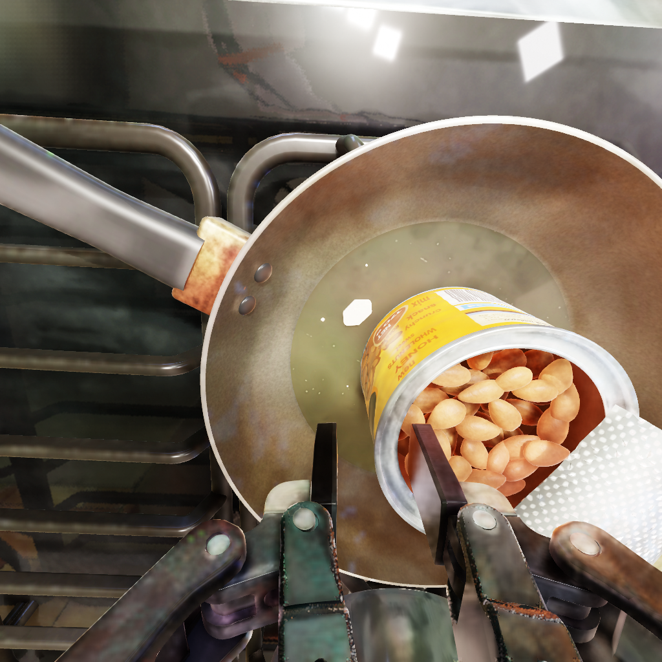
farther target (the stove grate located at (59, 445), the flat white hexagon located at (357, 313)): the stove grate
pixel (140, 414) depth from viewpoint: 26.6 centimetres
pixel (246, 316) camera range: 14.3 centimetres
pixel (591, 191) camera depth: 12.5 centimetres
camera range to pixel (81, 176): 11.5 centimetres
